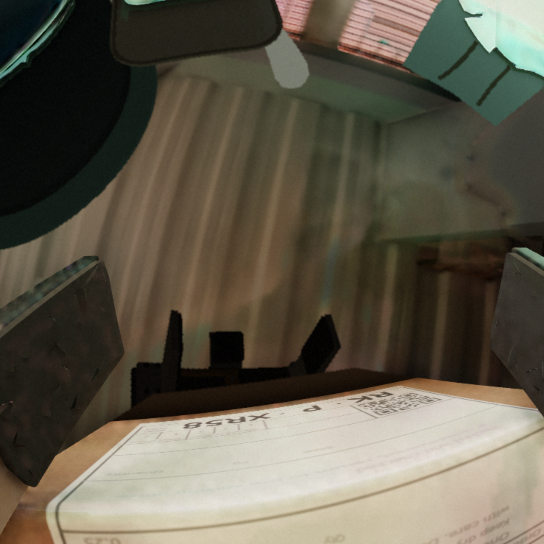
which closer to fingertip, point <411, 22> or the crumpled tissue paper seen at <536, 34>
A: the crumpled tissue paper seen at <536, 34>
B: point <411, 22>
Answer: B
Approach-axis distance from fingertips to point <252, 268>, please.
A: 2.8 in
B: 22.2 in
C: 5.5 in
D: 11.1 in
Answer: A
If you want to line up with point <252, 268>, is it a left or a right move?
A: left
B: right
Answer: A
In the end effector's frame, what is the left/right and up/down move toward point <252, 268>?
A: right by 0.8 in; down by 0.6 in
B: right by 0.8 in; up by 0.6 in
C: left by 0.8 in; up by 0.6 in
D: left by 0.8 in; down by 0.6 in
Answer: D
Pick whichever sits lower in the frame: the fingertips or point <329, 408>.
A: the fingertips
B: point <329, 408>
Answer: B
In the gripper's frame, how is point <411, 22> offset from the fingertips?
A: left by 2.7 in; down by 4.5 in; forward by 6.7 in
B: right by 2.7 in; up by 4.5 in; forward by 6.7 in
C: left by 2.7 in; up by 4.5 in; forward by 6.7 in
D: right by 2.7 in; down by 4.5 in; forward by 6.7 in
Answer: B
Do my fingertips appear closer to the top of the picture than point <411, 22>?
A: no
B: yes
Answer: A
